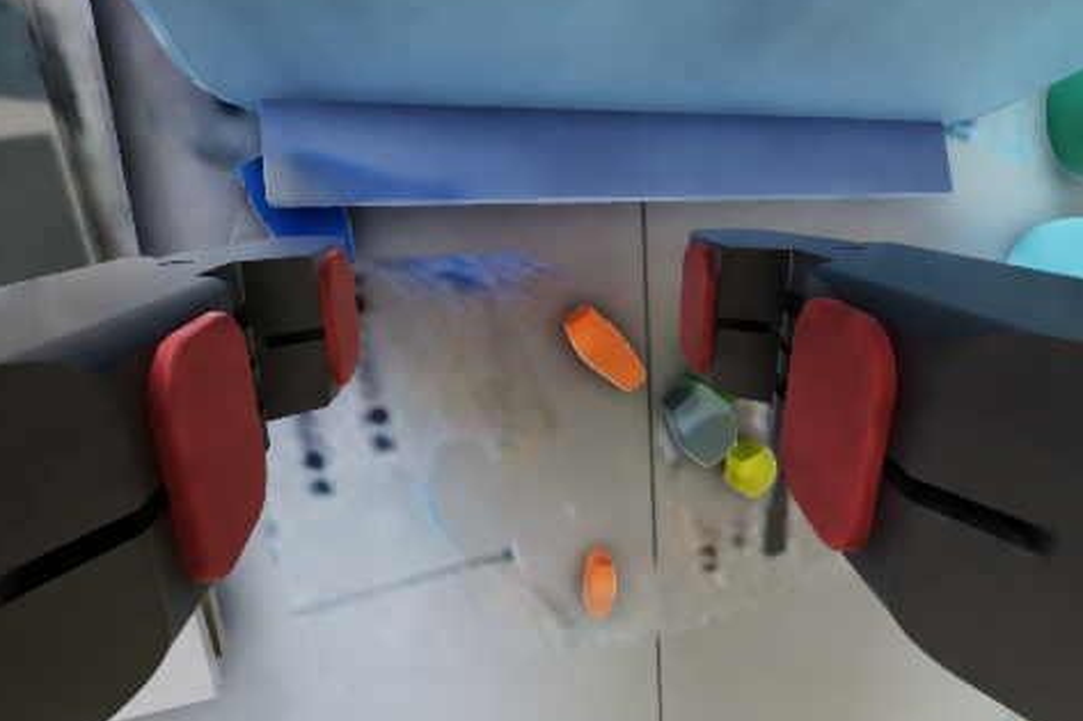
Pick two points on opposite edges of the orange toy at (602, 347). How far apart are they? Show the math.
Actual span: about 4.4 cm
Edge pixels: (569, 313), (639, 384)
Apparent span = sqrt((639 - 569)^2 + (384 - 313)^2) = 100 px
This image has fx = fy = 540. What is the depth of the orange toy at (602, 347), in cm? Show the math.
Distance from the camera = focal length * actual span / apparent span = 540 * 4.4 / 100 = 23.8 cm
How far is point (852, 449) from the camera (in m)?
0.071
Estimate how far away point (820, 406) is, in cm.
8.0
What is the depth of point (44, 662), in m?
0.053
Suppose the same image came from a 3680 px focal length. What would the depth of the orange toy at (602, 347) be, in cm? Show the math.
Distance from the camera = focal length * actual span / apparent span = 3680 * 4.4 / 100 = 161.9 cm
